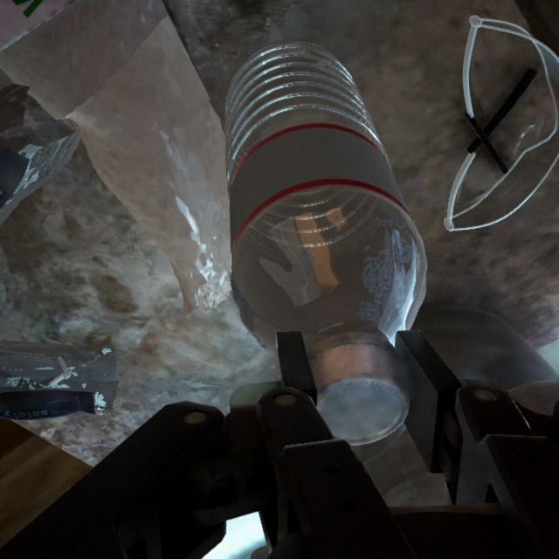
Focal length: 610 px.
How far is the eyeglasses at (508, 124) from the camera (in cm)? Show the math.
Actual span ≈ 12.7 cm
Endpoints: (497, 221), (521, 27)
Span in pixels = √((521 − 497)² + (221 − 27)²) = 195 px
Depth = focal length × actual span / span in pixels = 610 × 12.7 / 195 = 39.7 cm
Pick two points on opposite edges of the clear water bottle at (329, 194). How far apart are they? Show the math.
Actual span ≈ 5.8 cm
Endpoints: (229, 201), (399, 190)
Span in pixels = √((399 − 229)² + (201 − 190)²) = 170 px
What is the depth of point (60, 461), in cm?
133.8
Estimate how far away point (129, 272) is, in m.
0.48
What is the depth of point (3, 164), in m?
0.35
